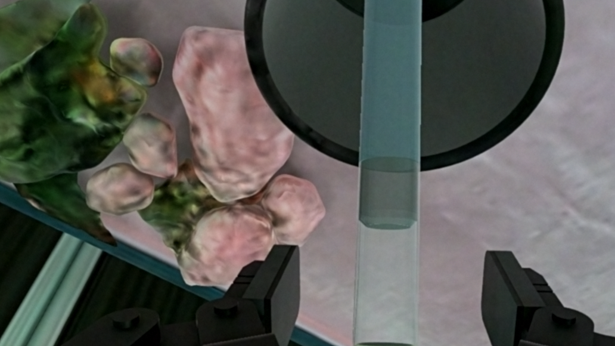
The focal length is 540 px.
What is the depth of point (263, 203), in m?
0.299
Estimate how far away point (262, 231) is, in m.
0.286
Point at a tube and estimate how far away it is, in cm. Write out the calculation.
Location: (383, 117)
Opposite edges: (359, 151), (420, 152)
Span in the image = sqrt((420 - 359)^2 + (152 - 151)^2) = 61 px
Physical span ≈ 1.9 cm
Distance from the camera = focal length * physical span / span in the image = 540 * 1.9 / 61 = 16.8 cm
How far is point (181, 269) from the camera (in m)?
0.315
